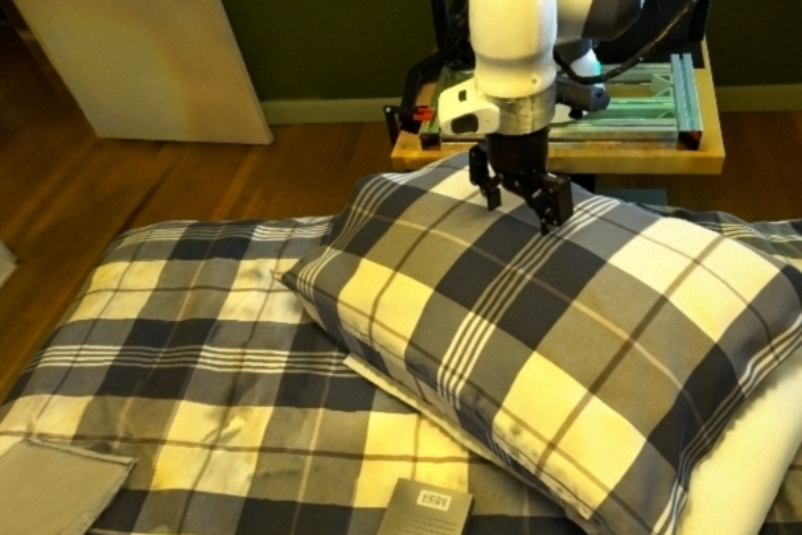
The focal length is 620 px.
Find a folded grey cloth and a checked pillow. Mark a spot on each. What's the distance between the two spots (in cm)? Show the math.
Folded grey cloth: pixel (49, 499), depth: about 85.8 cm
Checked pillow: pixel (480, 309), depth: about 75.8 cm
Offset in the image plane: about 64.1 cm
Depth offset = 85.8 - 75.8 = 10.0 cm
Distance = sqrt(offset in the image plane^2 + depth offset^2) = sqrt(64.1^2 + 10.0^2) = 64.9 cm
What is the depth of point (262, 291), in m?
1.128
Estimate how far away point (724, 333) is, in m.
0.720
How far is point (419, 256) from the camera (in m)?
0.830
